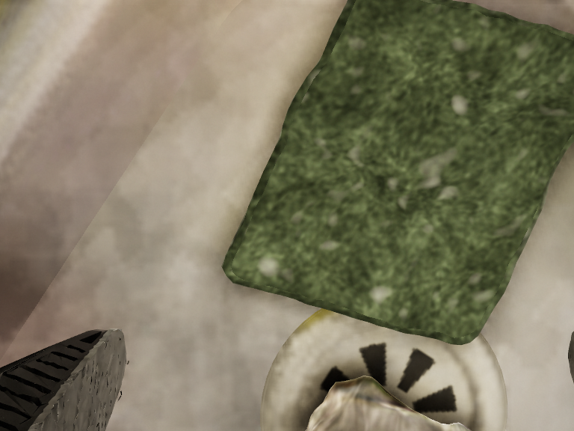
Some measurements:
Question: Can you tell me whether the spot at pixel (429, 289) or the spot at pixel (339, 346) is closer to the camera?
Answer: the spot at pixel (429, 289)

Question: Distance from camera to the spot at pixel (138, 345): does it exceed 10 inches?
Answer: no

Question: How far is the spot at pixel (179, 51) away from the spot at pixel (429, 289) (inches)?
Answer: It's about 4.0 inches.

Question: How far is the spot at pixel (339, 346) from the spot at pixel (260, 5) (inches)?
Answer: About 4.2 inches.

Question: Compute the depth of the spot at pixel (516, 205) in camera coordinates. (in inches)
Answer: Close to 6.8 inches.

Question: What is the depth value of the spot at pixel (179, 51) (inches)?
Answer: Approximately 7.7 inches.

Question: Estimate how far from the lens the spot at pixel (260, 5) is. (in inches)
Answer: Depth: 7.7 inches.

